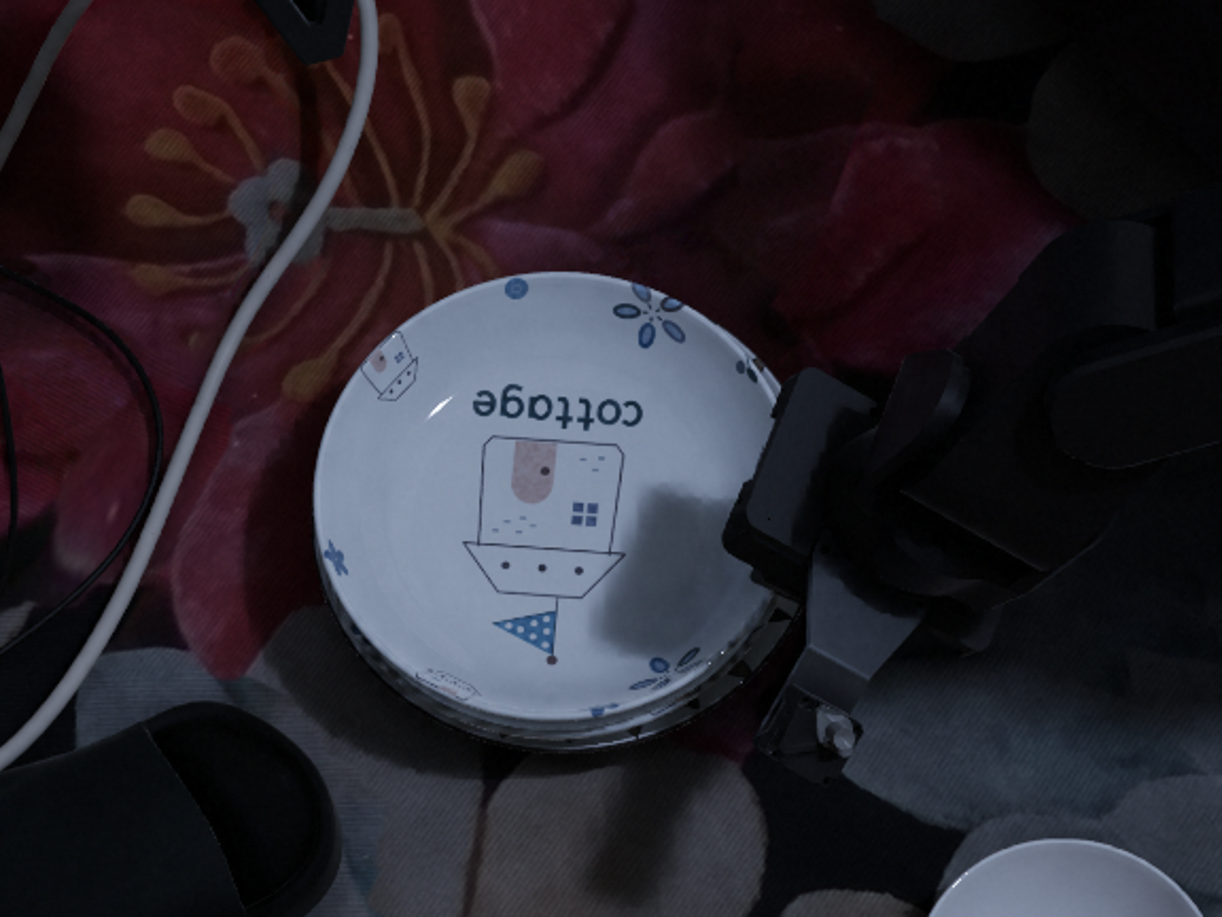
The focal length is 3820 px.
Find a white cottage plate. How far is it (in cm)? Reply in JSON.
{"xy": [552, 427], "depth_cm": 147.6}
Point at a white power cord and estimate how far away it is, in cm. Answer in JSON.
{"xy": [217, 372], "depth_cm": 153.6}
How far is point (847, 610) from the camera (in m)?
1.32
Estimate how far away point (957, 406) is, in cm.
124.2
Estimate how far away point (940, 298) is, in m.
1.53
